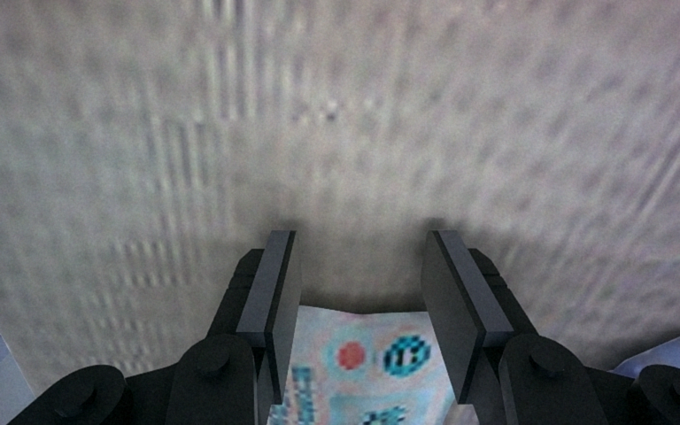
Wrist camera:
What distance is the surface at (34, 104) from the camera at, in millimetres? 85
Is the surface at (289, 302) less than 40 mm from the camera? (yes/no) no
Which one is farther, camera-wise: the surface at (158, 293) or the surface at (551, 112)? surface at (158, 293)
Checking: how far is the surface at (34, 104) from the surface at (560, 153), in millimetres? 132
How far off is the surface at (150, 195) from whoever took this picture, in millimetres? 97
